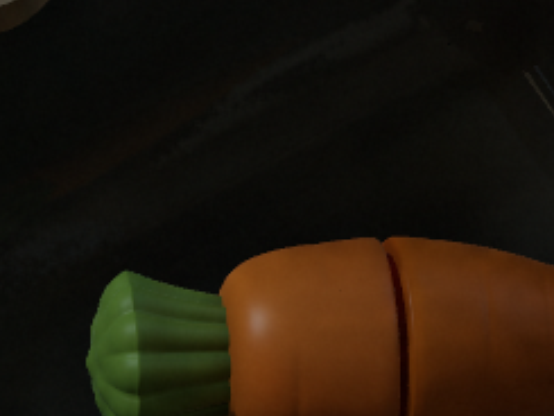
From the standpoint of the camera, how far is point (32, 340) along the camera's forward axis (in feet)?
2.798

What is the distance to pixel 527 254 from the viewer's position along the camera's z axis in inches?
33.82

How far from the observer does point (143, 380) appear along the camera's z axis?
2.659ft

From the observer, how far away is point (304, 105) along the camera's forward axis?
87.1 centimetres

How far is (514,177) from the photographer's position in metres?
0.866

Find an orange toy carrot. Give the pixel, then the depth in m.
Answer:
(539, 328), 0.820 m

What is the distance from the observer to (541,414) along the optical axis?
826 mm

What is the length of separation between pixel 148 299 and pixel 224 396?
0.020 m

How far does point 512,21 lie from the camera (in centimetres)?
87.6

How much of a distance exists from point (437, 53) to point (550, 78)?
0.067 feet

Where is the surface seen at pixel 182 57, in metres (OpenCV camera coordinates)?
(-0.016, -0.026, 0.859)

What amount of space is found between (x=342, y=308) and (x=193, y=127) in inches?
2.59

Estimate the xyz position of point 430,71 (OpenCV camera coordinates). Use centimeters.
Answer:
(2.7, -2.4, 87.6)

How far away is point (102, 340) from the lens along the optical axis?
81.7cm

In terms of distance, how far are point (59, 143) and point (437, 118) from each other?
0.067m
